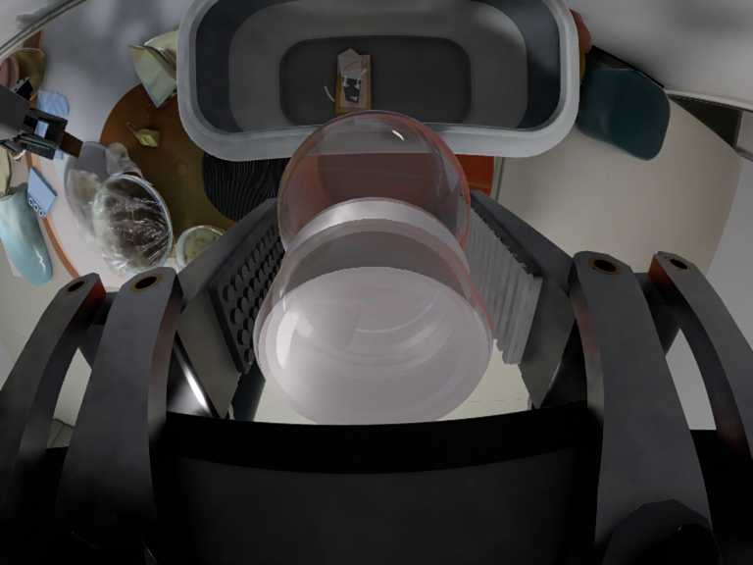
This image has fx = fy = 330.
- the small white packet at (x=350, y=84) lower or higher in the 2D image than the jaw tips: higher
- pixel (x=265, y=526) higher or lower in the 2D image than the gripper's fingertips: lower
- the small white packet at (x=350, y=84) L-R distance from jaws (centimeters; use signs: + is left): 2.9
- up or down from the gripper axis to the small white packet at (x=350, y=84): up
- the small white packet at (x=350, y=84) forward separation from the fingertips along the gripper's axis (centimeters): 33.3
